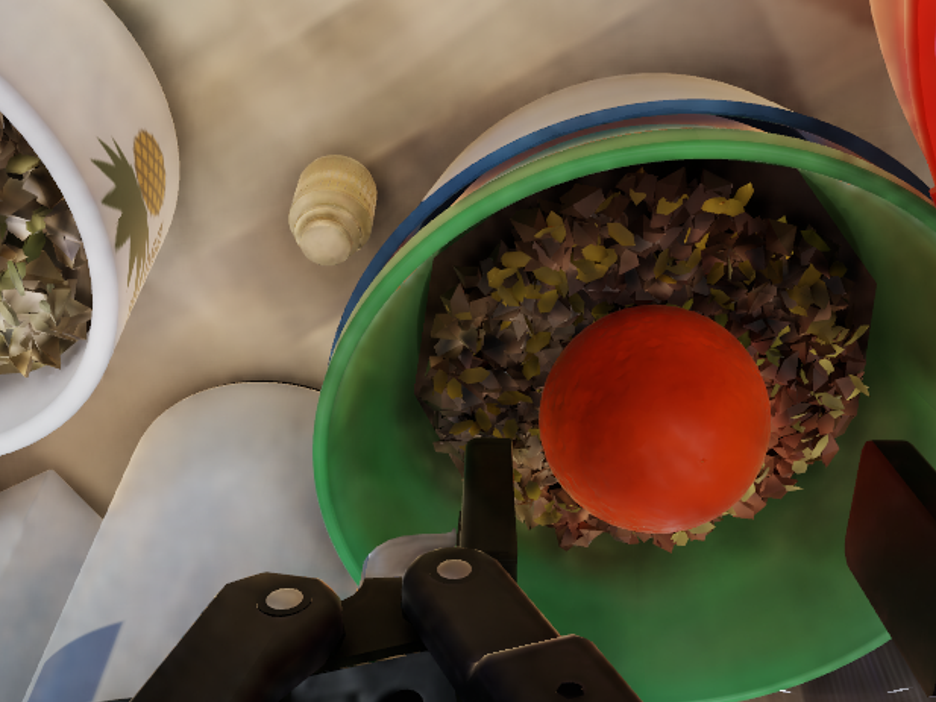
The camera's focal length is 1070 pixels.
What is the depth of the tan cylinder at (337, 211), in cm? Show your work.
Actual span ≈ 1.5 cm
Opposite edges: (292, 200), (373, 220)
Span in pixels = √((373 − 292)² + (220 − 200)²) = 83 px
Distance = focal length × actual span / span in pixels = 1070 × 1.5 / 83 = 19.3 cm
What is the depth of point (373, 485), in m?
0.200
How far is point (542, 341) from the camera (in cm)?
20.1
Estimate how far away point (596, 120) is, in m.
0.156
